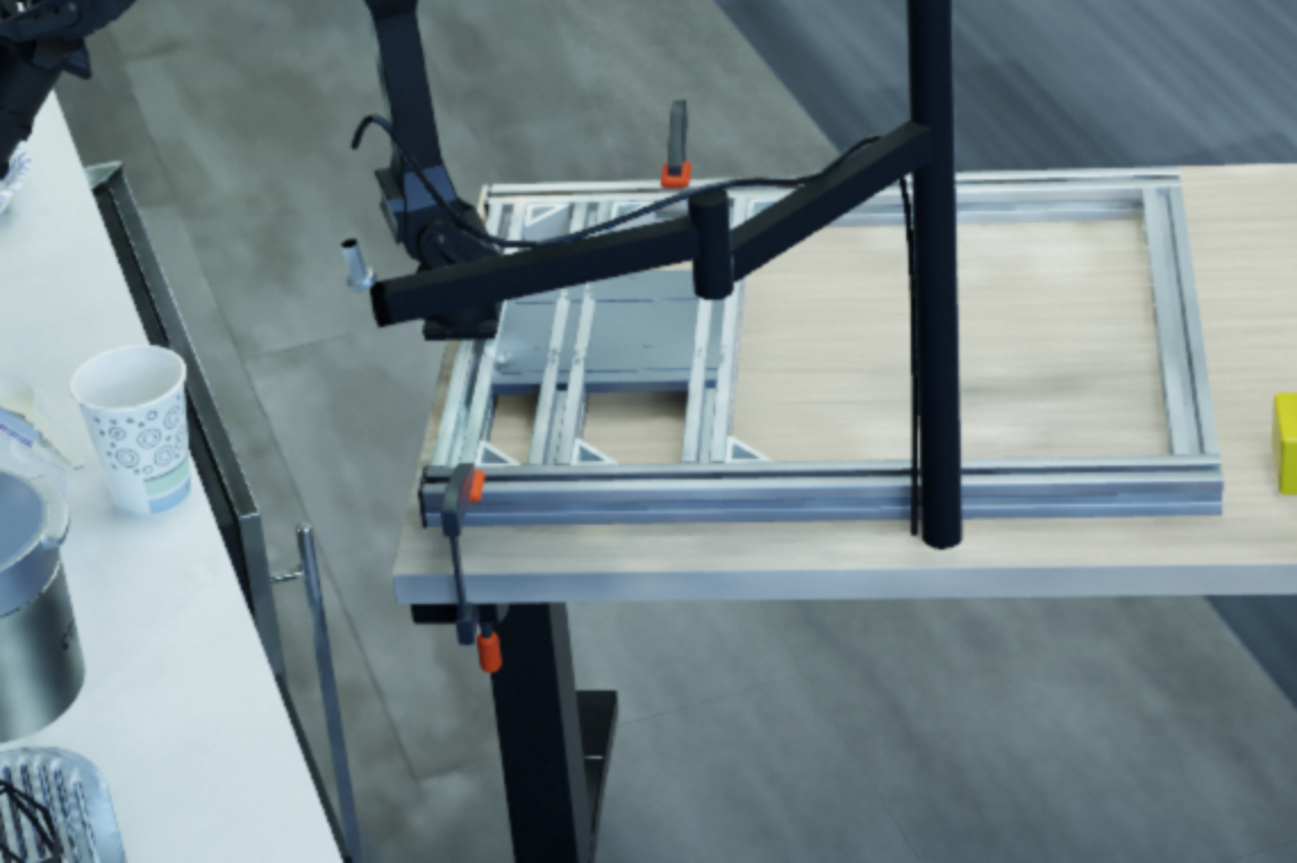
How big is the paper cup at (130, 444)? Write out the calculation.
Physical size: about 13.2 cm
Edge pixels: (126, 345), (134, 517)
Size in the image = sqrt((134 - 126)^2 + (517 - 345)^2) = 172 px
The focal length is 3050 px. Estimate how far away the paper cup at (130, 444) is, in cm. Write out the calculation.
Depth = focal length * physical size / size in the image = 3050 * 13.2 / 172 = 234.1 cm
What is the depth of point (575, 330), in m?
2.633
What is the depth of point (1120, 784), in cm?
327.0
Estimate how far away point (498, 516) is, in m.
2.455
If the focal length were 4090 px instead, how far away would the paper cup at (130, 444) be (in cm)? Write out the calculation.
Depth = focal length * physical size / size in the image = 4090 * 13.2 / 172 = 313.9 cm
